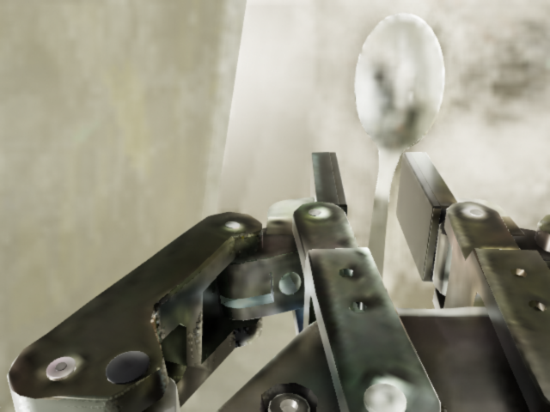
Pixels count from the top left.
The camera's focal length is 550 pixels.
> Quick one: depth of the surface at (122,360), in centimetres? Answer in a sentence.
As far as I can tell, the surface at (122,360) is 8.1 cm from the camera.
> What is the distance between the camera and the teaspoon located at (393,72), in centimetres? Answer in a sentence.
From the lens, the teaspoon located at (393,72) is about 19.9 cm away.
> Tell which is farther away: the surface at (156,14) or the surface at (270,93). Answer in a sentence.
From the camera's viewpoint, the farther of the surface at (156,14) and the surface at (270,93) is the surface at (270,93).
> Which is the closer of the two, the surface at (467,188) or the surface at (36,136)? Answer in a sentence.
Of the surface at (467,188) and the surface at (36,136), the camera is closer to the surface at (36,136).
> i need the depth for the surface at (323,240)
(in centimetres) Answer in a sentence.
The scene depth at the surface at (323,240) is 11.3 cm.
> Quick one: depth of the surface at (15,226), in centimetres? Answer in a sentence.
The surface at (15,226) sits 16.2 cm from the camera.
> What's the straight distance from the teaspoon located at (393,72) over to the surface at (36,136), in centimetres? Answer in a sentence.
The real-world distance between the teaspoon located at (393,72) and the surface at (36,136) is approximately 12.1 cm.
